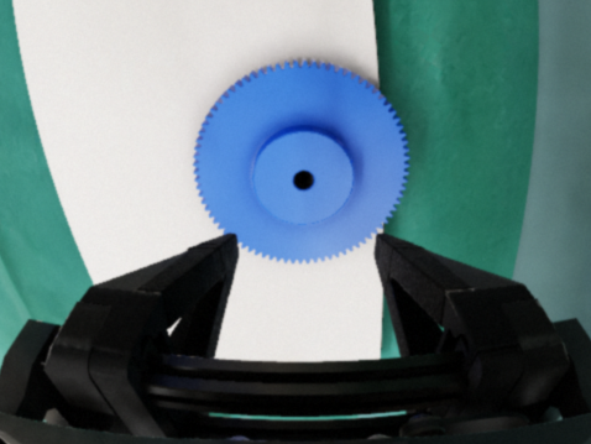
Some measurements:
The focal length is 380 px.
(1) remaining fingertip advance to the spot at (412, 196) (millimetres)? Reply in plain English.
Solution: To be level with the spot at (412, 196), the gripper must still advance 92 mm.
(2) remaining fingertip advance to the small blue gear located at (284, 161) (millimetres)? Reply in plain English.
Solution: To be level with the small blue gear located at (284, 161), the gripper must still advance 49 mm.
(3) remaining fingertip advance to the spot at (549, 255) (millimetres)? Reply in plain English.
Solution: To be level with the spot at (549, 255), the gripper must still advance 64 mm.
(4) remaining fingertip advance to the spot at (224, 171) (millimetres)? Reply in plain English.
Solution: To be level with the spot at (224, 171), the gripper must still advance 57 mm.
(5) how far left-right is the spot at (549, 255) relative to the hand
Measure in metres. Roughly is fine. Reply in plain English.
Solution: Relative to the jaws, the side-to-side position of the spot at (549, 255) is 0.19 m to the right.
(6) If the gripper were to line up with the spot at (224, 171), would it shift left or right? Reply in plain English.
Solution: Aligning the TCP with the spot at (224, 171) requires a shift to the left.
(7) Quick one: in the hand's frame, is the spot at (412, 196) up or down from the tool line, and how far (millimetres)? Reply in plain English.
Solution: The TCP, moving up or down in the end effector's frame to center on the spot at (412, 196), needs to go 27 mm down.
